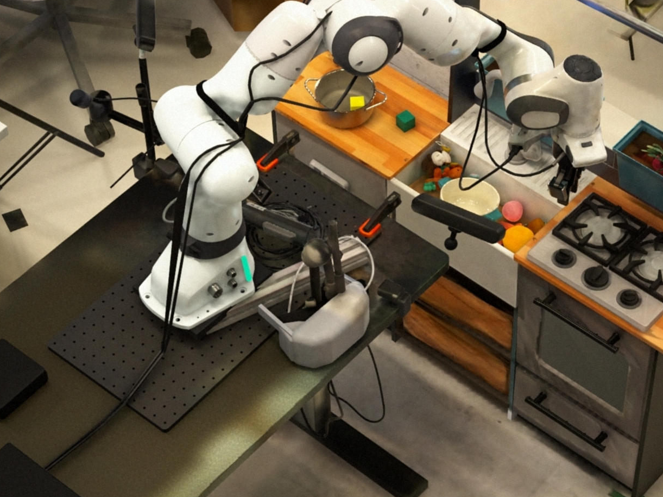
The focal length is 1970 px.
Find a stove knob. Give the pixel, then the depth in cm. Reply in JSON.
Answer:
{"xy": [600, 280], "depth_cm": 383.4}

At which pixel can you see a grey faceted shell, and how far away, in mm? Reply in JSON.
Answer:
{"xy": [303, 332], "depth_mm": 3524}

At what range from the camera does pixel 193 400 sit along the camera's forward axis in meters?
3.530

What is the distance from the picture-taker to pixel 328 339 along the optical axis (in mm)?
3523

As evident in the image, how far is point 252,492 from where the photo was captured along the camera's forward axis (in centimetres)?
425.3

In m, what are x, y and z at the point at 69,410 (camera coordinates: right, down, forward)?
(-0.469, 0.290, 3.535)

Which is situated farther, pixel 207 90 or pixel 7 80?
pixel 7 80

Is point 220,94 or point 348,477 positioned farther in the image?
point 348,477

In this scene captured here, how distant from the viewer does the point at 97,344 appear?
11.863ft

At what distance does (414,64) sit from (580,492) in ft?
3.226

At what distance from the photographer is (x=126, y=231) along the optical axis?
12.479ft

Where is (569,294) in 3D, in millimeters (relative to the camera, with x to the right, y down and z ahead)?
(467, 89, 3859)

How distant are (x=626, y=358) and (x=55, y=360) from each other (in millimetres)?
1121

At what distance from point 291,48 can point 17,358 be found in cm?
78.2

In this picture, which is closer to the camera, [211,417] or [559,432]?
[211,417]

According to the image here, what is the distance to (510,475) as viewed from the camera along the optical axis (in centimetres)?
426.3

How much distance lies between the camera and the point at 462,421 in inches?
171.56

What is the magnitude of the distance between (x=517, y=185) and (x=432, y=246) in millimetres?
372

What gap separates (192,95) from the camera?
133.04 inches
